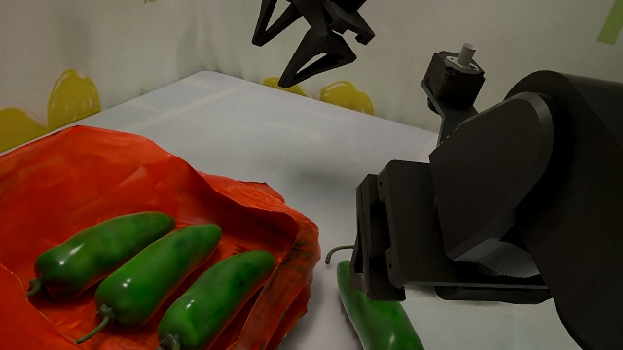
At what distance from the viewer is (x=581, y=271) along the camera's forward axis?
20.3cm

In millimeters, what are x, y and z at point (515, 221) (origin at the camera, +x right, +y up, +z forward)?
(82, -18, 238)

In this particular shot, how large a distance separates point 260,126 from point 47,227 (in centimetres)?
39.2

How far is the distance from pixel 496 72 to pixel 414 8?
0.517 feet

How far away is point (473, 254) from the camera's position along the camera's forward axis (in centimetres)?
26.3

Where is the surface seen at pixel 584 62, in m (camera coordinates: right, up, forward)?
(0.394, 0.162, 0.859)

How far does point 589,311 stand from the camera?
0.200m

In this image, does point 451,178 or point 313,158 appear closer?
point 451,178

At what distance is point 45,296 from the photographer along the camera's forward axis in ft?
1.302

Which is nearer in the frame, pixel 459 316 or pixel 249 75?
pixel 459 316

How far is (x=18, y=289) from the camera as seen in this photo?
0.324 metres

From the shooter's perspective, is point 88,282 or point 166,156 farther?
point 166,156

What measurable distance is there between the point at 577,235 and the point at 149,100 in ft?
2.233

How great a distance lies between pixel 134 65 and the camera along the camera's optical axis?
0.787 metres

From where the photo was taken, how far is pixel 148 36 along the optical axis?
0.806 m

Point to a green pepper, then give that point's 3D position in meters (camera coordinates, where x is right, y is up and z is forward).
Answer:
(122, 309), at (-0.117, -0.083, 0.367)

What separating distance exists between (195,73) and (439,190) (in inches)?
29.68

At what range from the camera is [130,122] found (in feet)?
2.356
